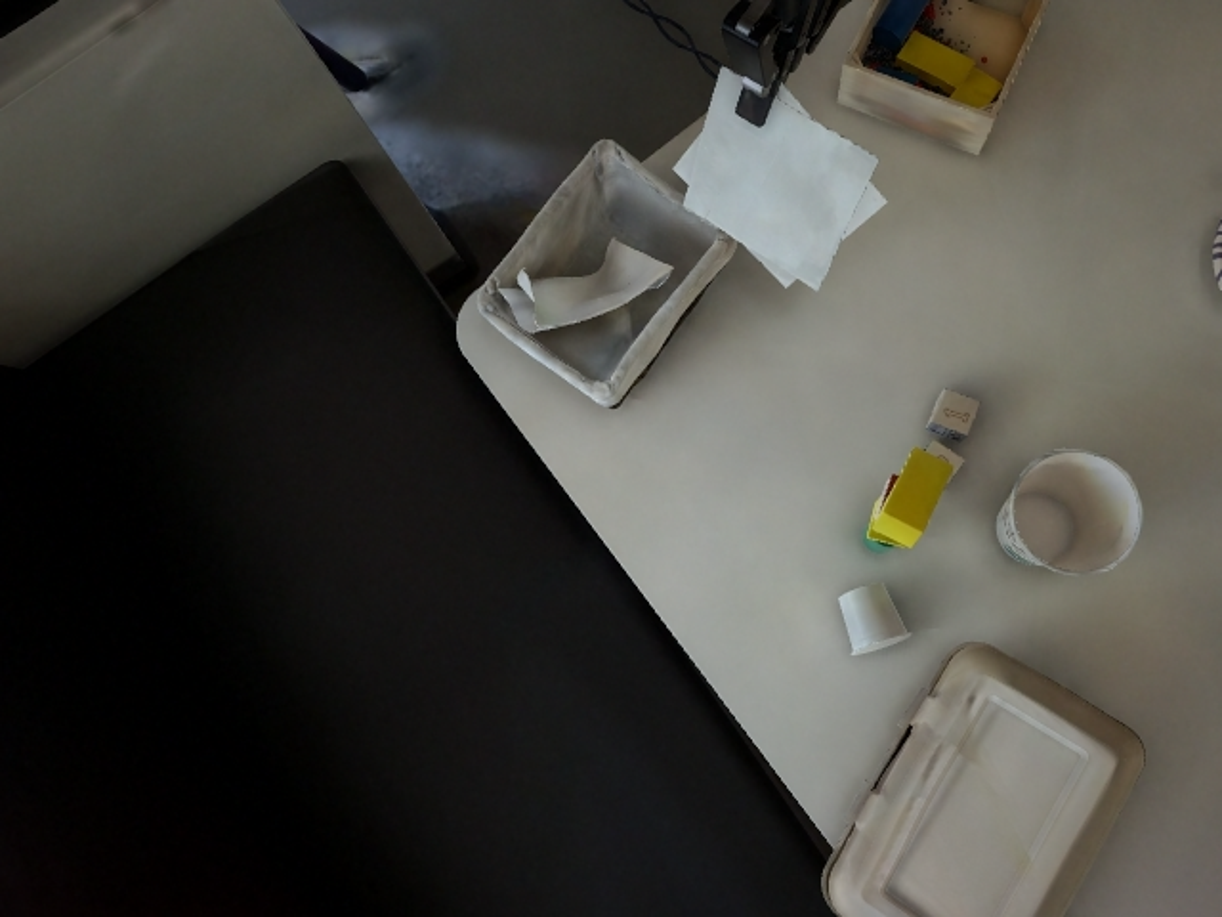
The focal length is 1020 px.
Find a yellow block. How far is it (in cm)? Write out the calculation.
Pixel: (921, 495)
Edge pixels: (893, 538), (934, 456)
Apparent size = √((934 - 893)² + (538 - 456)²) = 92 px
Actual size ≈ 6.3 cm
Distance = focal length × actual size / apparent size = 1020 × 6.3 / 92 = 69.8 cm
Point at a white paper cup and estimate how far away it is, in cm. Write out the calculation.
Pixel: (1100, 512)
Edge pixels: (1056, 571), (1091, 449)
Apparent size = √((1091 - 1056)² + (571 - 449)²) = 127 px
Actual size ≈ 9.0 cm
Distance = focal length × actual size / apparent size = 1020 × 9.0 / 127 = 72.3 cm
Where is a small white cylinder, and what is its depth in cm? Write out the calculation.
Pixel: (867, 606)
Edge pixels: (862, 586), (882, 647)
Apparent size = √((882 - 862)² + (647 - 586)²) = 64 px
Actual size ≈ 5.0 cm
Distance = focal length × actual size / apparent size = 1020 × 5.0 / 64 = 79.7 cm
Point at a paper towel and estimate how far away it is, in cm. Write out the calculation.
Pixel: (751, 186)
Edge pixels: (704, 123), (847, 235)
Apparent size = √((847 - 704)² + (235 - 123)²) = 182 px
Actual size ≈ 12.6 cm
Distance = focal length × actual size / apparent size = 1020 × 12.6 / 182 = 70.6 cm
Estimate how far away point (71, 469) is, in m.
1.196
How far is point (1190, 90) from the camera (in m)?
0.864
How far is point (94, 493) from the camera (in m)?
1.203
